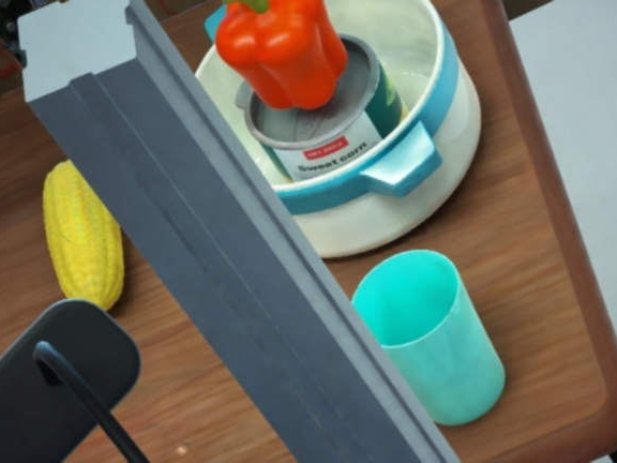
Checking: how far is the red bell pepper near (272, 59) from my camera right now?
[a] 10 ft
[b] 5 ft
[b]
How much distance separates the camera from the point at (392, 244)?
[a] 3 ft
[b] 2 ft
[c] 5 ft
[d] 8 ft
[c]
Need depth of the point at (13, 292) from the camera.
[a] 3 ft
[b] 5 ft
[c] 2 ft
[b]
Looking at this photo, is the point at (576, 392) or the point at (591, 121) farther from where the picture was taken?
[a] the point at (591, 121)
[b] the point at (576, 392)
[a]
